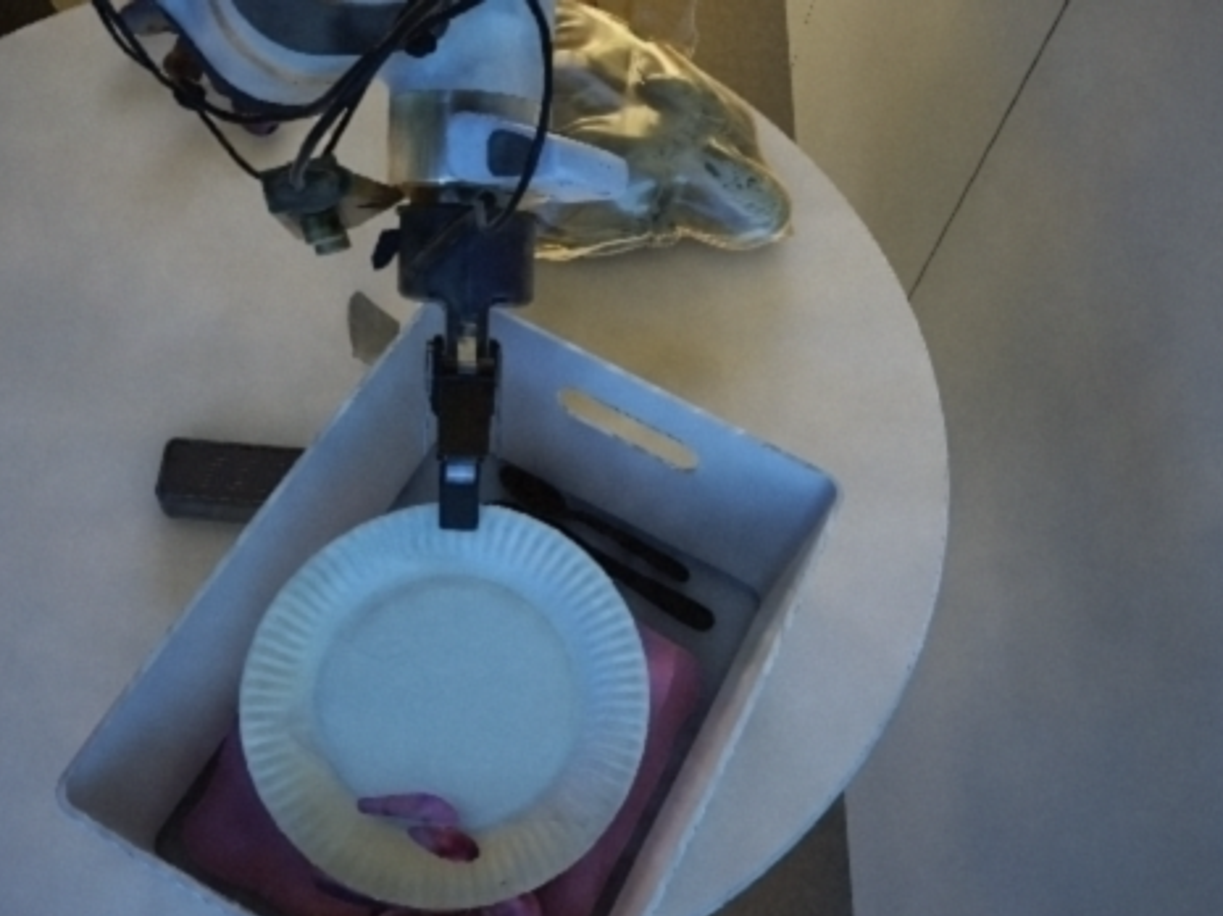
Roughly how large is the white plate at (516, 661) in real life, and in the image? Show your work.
True size ≈ 22.3 cm
Opposite edges: (300, 852), (591, 560)
Size in pixels = sqrt((591 - 300)^2 + (852 - 560)^2) = 412 px
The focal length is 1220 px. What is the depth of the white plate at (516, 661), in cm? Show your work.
Distance from the camera = focal length * true size / size in pixels = 1220 * 22.3 / 412 = 66.0 cm
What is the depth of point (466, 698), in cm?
69.1
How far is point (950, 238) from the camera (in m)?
1.658
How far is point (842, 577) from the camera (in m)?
0.908
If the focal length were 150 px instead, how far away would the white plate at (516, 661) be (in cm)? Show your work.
Distance from the camera = focal length * true size / size in pixels = 150 * 22.3 / 412 = 8.1 cm
